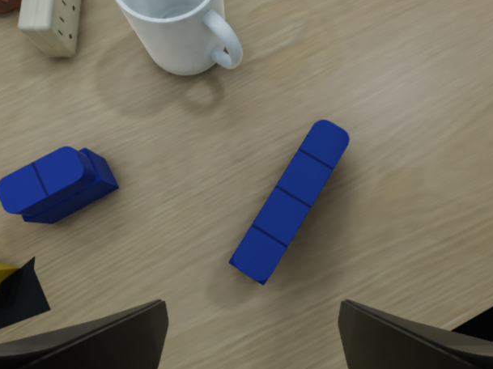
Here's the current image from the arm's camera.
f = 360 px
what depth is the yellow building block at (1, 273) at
approx. 10.9 inches
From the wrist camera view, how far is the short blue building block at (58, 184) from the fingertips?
approx. 7.7 inches
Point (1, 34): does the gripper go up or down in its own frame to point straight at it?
up
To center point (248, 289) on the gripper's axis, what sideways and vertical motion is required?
left: 0.2 inches and down: 5.1 inches
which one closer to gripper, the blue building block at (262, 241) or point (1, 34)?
the blue building block at (262, 241)
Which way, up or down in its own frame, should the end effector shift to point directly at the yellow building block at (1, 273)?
down
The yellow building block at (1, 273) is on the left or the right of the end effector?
left
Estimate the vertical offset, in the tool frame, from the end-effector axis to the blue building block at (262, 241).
down: 2.5 inches
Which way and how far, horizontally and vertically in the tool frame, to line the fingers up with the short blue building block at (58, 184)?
left: 5.4 inches and down: 1.3 inches
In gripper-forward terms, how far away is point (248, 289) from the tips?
approx. 5.0 inches
